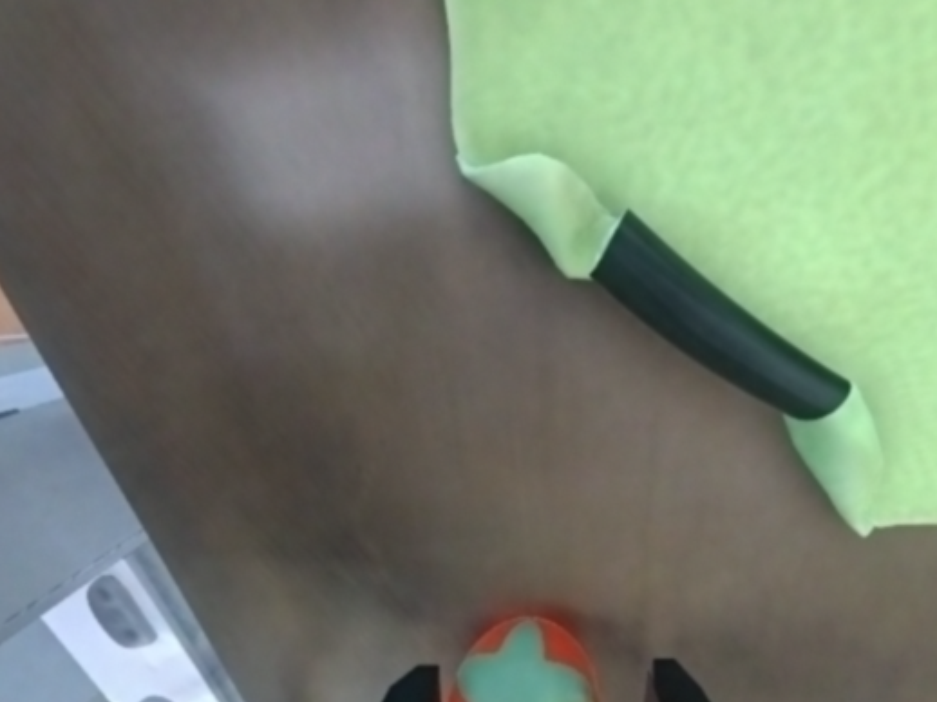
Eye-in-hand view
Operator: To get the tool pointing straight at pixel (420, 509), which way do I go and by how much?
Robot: left by 3.3cm; up by 4.4cm
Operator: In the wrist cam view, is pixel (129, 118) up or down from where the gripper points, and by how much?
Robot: up by 13.5cm
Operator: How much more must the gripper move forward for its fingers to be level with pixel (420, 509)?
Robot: ~1.7cm
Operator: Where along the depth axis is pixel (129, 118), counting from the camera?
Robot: ~7.2cm
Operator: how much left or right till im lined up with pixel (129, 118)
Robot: left by 8.3cm
